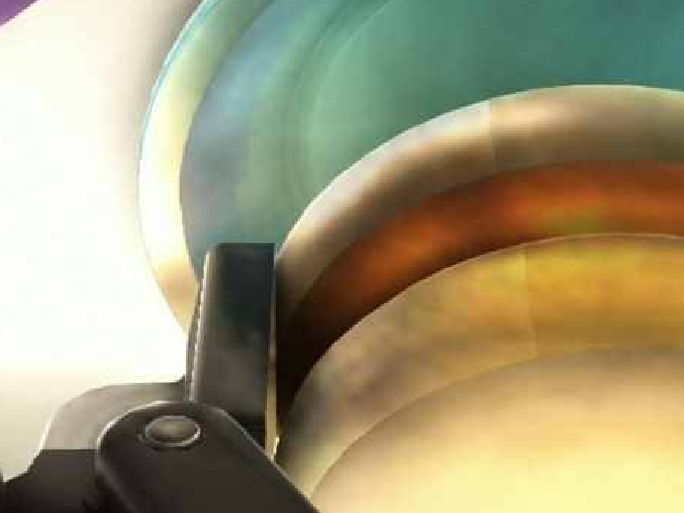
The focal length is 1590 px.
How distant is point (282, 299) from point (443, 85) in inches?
1.70

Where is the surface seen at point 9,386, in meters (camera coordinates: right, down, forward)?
(-0.047, 0.019, 0.225)

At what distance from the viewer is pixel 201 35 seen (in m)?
0.17

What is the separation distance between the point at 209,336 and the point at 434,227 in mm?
23

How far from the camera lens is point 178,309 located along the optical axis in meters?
0.19

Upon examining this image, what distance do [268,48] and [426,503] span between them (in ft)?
0.20

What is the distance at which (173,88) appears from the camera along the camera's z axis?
0.556 feet

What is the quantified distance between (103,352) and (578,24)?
0.08 m

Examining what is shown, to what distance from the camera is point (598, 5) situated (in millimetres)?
179

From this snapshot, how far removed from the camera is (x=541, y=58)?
18.4cm

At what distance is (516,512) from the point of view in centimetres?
14.1

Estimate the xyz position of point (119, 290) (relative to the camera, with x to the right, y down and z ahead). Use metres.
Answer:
(-0.030, 0.005, 0.213)

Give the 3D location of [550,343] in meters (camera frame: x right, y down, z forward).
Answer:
(0.017, 0.007, 0.131)

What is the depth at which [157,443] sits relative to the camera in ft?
0.39

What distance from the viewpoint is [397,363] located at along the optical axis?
13.6 centimetres

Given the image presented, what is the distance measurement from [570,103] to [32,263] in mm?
91

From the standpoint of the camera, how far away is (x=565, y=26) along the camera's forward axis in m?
0.18
